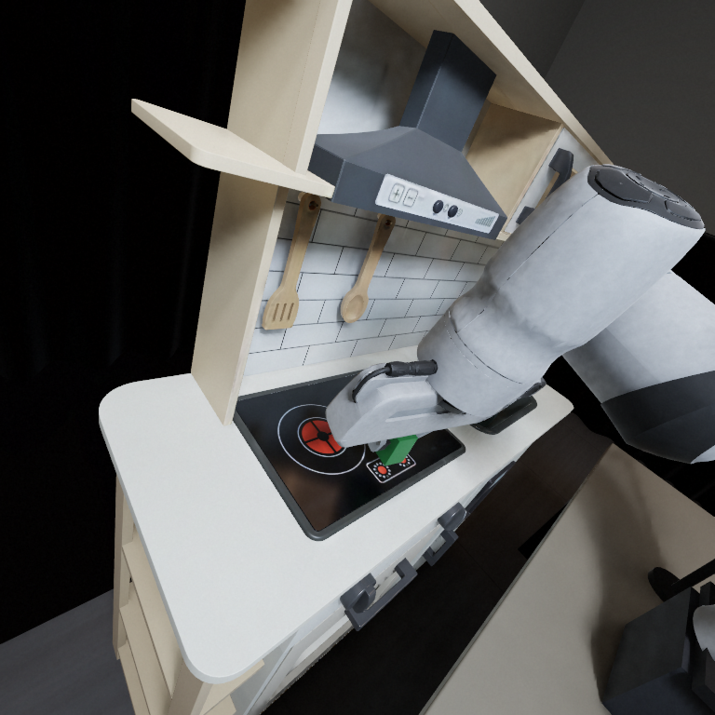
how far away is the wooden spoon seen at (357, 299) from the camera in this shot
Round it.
I'd say 0.48 m.
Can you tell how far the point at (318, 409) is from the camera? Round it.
Roughly 0.46 m from the viewpoint.
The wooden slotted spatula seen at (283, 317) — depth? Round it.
It's 0.41 m away.
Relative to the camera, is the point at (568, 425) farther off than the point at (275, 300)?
Yes
